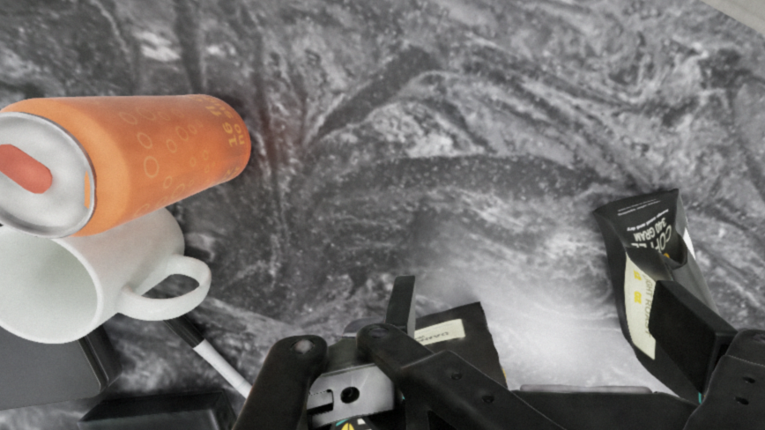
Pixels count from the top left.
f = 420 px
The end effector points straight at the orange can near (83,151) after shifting 7.3 inches to the left and 2.0 inches up.
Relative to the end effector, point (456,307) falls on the left.
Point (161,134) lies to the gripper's left.
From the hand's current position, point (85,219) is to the left.
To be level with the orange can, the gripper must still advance 0.8 inches.
